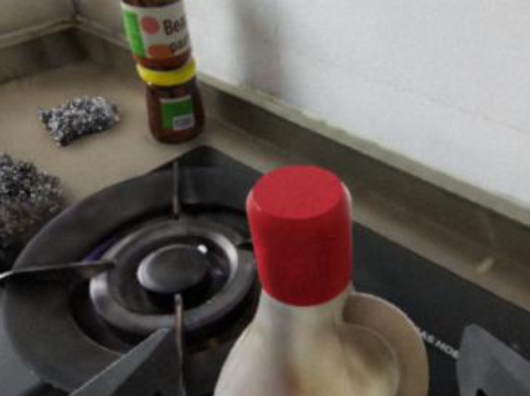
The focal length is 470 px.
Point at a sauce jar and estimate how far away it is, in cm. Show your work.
Location: (146, 19)
Edge pixels: (135, 58), (192, 48)
Apparent span = √((192 − 135)² + (58 − 48)²) = 58 px
True span ≈ 6.2 cm
Depth = focal length × true span ÷ apparent span = 470 × 6.2 ÷ 58 = 50.2 cm
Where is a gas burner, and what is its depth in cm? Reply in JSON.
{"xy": [37, 269], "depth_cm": 35.0}
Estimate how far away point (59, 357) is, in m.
0.312
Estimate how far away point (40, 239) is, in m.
0.387
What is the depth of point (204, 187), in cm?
44.8
